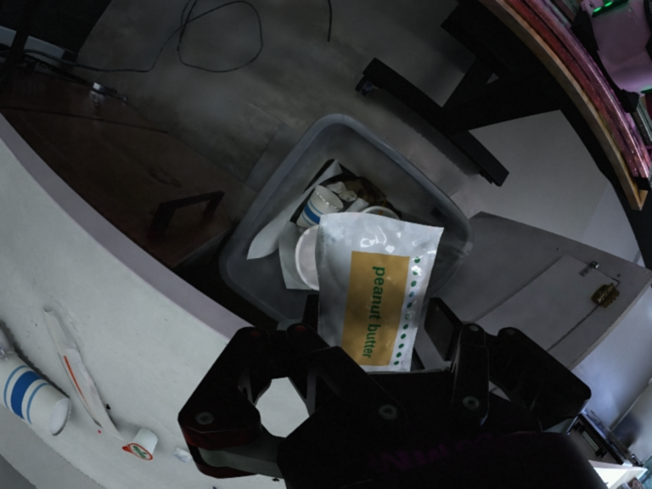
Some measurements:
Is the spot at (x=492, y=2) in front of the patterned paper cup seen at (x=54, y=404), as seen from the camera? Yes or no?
no
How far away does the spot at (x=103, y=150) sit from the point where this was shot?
39.1 centimeters
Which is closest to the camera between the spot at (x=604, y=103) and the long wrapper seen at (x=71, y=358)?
the long wrapper seen at (x=71, y=358)
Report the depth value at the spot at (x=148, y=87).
90.6 centimeters
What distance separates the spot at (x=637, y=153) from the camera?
25.9 centimeters
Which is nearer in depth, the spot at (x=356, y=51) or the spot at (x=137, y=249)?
the spot at (x=137, y=249)
